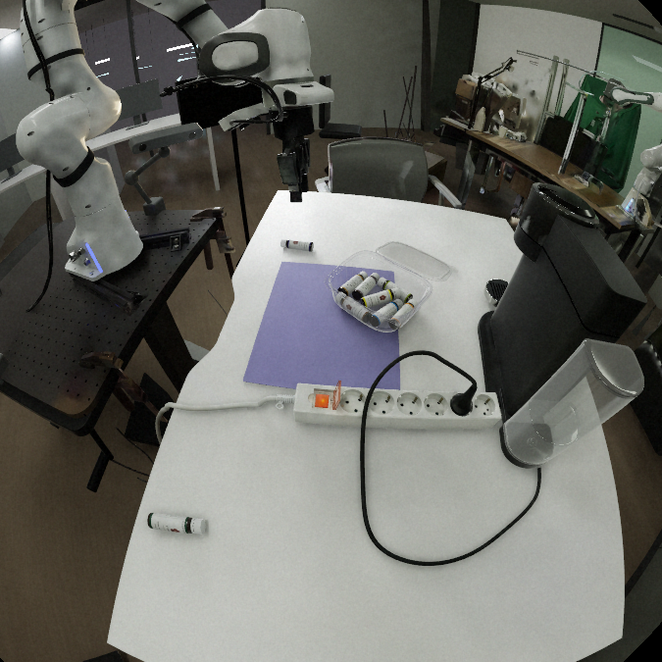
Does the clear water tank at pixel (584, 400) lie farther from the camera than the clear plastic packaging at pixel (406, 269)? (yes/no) no
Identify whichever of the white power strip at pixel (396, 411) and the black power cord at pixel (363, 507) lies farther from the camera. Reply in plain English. The white power strip, by depth.
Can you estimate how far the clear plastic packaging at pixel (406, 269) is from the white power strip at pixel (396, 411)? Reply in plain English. I'd say 30.8 centimetres.
